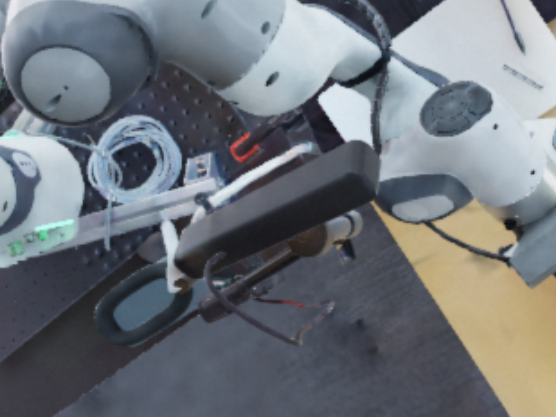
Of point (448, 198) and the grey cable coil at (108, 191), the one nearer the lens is point (448, 198).
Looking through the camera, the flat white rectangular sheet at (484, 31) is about 0.961m away.
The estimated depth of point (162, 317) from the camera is 0.988m.
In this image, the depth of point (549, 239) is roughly 0.759m.
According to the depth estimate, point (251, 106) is 0.668m from the camera.
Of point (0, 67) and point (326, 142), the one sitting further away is point (326, 142).
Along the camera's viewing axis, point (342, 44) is 0.712m out.
